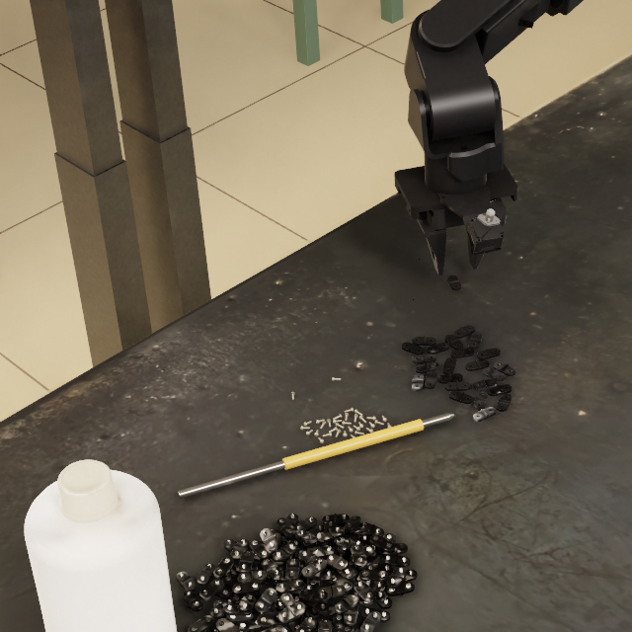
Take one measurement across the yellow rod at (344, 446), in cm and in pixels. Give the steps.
Physical size: about 24.9 cm
Endpoints: (177, 495), (454, 414)
Size in the image = sqrt((454 - 177)^2 + (495 - 414)^2) = 289 px
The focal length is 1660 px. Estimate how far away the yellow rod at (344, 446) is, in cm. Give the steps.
Depth = focal length * physical size / size in the image = 1660 * 24.9 / 289 = 143.0 cm
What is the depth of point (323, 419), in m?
1.453
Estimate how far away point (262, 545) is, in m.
1.317
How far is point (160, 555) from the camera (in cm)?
116.1
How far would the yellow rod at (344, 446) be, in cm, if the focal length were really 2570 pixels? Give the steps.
Depth = focal length * physical size / size in the image = 2570 * 24.9 / 289 = 221.4 cm
